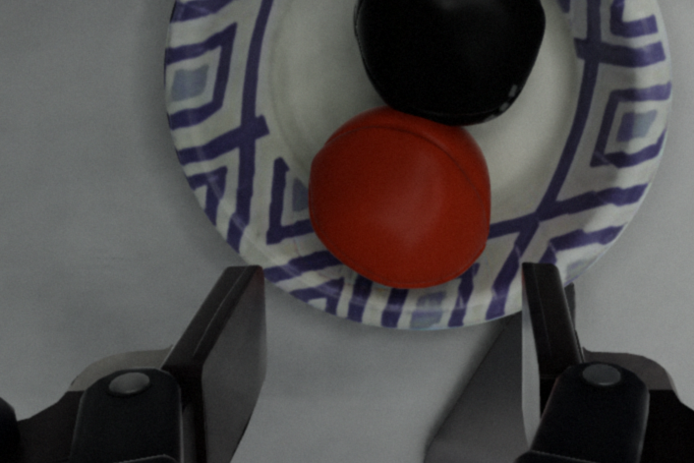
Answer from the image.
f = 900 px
you're the gripper. is the black round toy @ (450, 37) less than 8.2 in from your fingertips? (yes/no)
=> yes
you're the gripper. is the red toy @ (381, 189) less than 6.8 in from your fingertips? (yes/no)
=> yes
you're the gripper. is pixel (76, 117) less than 4 in from your fingertips? (yes/no)
=> no
you're the gripper. is pixel (97, 190) less than 3.1 in from your fingertips? (yes/no)
=> no
